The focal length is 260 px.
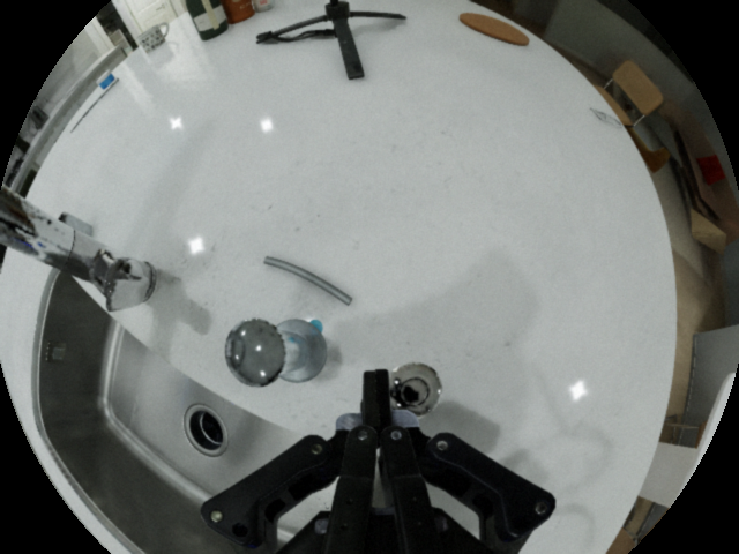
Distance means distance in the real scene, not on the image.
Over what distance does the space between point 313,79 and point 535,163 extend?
0.322 meters

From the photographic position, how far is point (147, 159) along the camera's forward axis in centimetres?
27.1

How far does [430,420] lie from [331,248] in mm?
168

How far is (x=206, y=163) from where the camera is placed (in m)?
0.258

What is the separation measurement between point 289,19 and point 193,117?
1.297ft

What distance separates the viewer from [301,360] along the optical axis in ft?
0.562

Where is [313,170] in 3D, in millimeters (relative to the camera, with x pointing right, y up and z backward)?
(-57, 109, -248)

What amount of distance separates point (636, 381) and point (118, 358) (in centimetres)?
98.9

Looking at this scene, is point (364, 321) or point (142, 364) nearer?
point (364, 321)

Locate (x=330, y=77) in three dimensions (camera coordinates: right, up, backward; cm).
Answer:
(-5.5, 28.5, -29.6)

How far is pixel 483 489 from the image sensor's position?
65mm

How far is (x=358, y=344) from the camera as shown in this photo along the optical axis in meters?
0.204

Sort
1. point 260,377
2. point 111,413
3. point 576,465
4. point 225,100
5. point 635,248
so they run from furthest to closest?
1. point 111,413
2. point 225,100
3. point 635,248
4. point 576,465
5. point 260,377

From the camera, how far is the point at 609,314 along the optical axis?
20.4cm

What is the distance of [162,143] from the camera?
0.277 meters

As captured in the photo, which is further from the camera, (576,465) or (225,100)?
(225,100)

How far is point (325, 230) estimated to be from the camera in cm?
23.0
